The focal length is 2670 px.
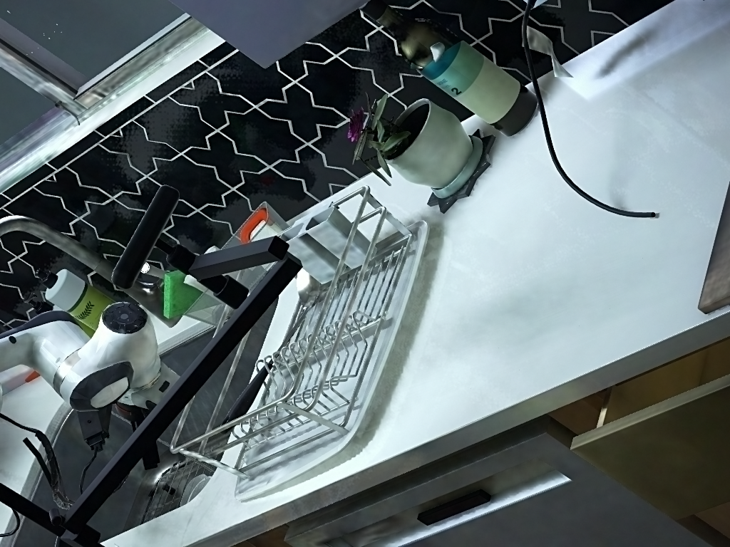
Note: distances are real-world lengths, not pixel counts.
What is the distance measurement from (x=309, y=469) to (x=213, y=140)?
0.72m

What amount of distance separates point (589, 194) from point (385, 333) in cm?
41.2

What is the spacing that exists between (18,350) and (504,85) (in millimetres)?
883

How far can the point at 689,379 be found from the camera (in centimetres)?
345.7

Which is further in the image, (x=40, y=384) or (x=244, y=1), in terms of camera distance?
(x=40, y=384)

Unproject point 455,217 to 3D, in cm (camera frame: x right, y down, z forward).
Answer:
(13.0, -8.1, 385.6)

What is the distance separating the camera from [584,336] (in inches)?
131.88

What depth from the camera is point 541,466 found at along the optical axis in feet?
11.69

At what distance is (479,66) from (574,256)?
1.371 feet

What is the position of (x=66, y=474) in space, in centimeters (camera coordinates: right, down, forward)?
(-52.8, 35.7, 473.5)

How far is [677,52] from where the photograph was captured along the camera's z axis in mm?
3578

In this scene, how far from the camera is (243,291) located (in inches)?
140.99

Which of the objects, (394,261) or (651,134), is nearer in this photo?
(651,134)

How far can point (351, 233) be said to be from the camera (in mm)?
3775

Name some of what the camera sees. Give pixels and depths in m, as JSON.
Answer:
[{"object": "saucer", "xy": [443, 194], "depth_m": 3.887}, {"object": "bottle", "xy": [424, 50], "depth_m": 3.755}, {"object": "potted plant", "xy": [416, 154], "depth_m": 3.831}, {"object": "metal dish rack", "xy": [299, 377], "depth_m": 3.647}]

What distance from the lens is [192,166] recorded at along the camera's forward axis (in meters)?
4.32

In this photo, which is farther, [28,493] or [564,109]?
[28,493]

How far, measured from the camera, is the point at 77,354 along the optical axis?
4111 mm
